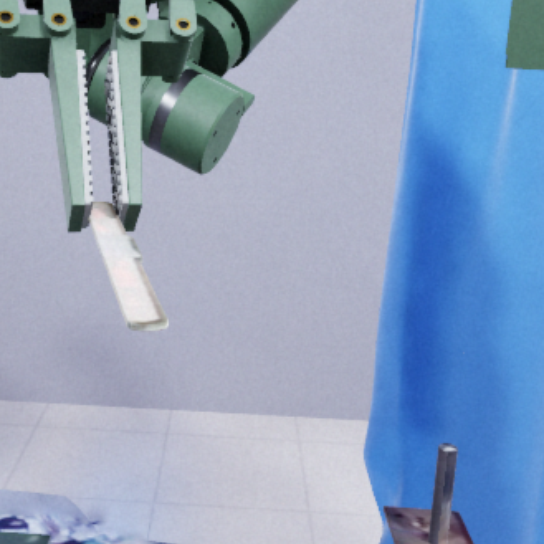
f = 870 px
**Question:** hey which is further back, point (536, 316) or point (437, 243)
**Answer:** point (536, 316)

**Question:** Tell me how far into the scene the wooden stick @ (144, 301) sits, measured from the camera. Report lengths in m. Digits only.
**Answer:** 0.24

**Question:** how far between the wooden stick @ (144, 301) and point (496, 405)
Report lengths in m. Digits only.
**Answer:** 1.29

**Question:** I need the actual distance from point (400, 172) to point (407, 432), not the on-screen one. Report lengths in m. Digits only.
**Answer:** 0.41

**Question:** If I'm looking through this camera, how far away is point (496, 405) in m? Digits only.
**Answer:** 1.45

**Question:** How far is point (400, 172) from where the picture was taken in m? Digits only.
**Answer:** 1.18

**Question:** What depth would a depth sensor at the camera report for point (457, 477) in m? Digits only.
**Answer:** 1.42

